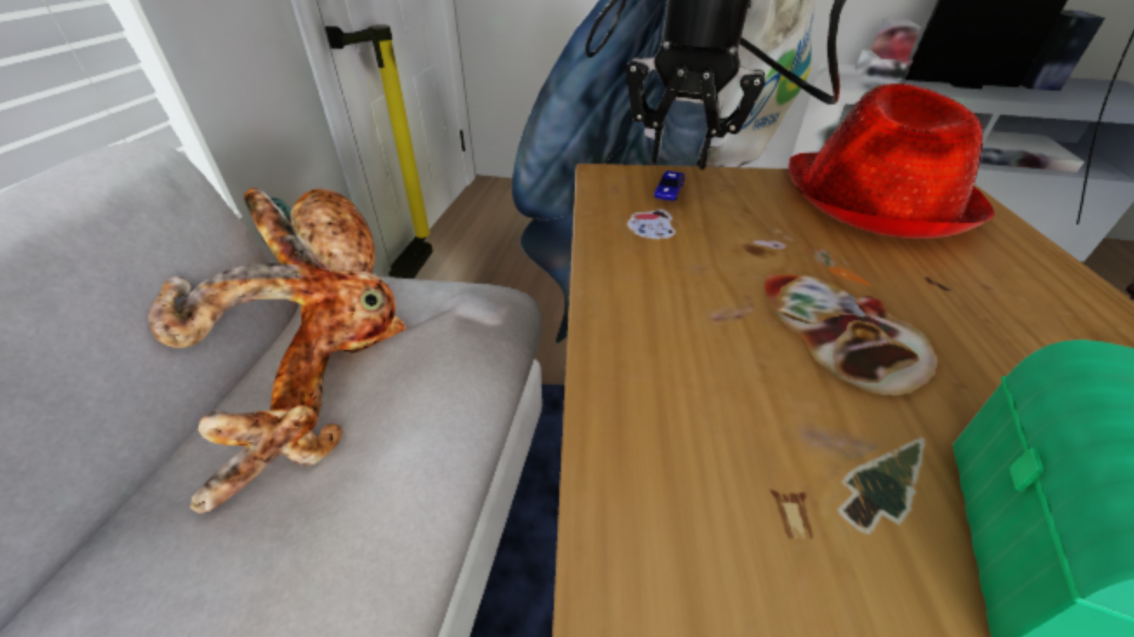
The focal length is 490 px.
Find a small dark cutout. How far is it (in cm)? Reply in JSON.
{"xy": [871, 350], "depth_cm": 37.5}
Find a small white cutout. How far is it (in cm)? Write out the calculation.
Location: (809, 301)
Edges: (776, 299), (853, 299)
Apparent span = 853 − 776 = 77 px
Real span ≈ 6.6 cm
Distance from the camera = focal length × real span / apparent span = 490 × 6.6 / 77 = 42.0 cm
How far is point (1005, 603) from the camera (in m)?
0.229
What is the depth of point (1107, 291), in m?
0.446
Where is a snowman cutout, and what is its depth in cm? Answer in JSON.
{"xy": [828, 335], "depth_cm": 39.2}
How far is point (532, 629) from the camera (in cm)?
107.1
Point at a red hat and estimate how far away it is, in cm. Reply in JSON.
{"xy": [915, 192], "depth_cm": 49.1}
